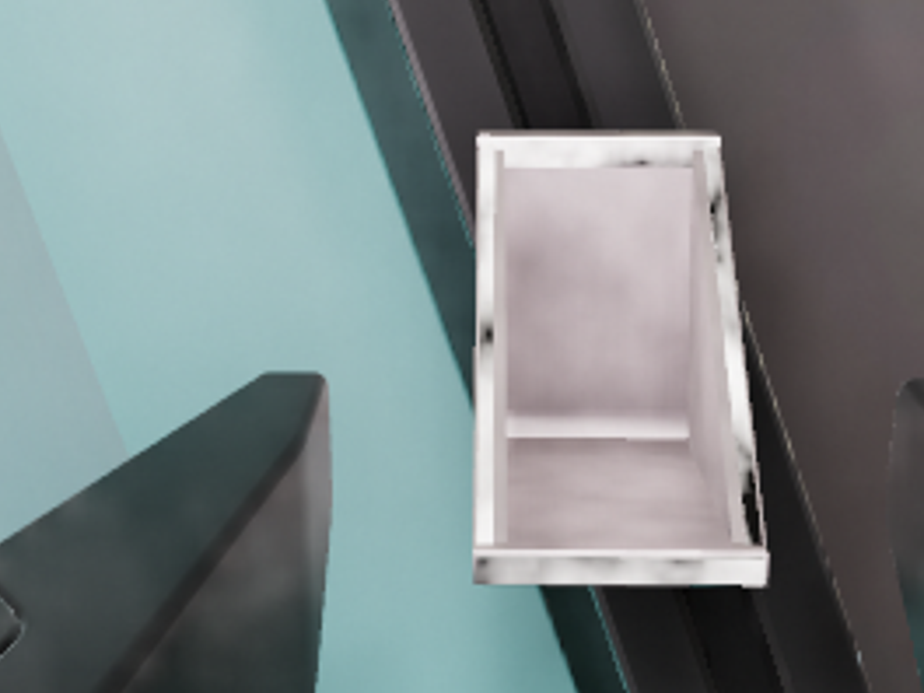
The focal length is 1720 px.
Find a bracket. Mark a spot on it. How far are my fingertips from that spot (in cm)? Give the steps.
Where the fingertips would meet: at (609, 455), depth ≈ 11.1 cm
Bracket: at (631, 474), depth ≈ 12.5 cm
Ahead = object depth − fingertip depth = 12.5 − 11.1 = 1.4 cm
Right of the fingertips ≈ 0.3 cm
Down from the fingertips ≈ 0.3 cm
Total distance = √(ahead² + right² + down²) = √(1.4² + 0.3² + 0.3²) = 1.5 cm
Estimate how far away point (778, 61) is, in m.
0.156
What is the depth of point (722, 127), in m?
0.157
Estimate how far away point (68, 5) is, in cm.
15.3
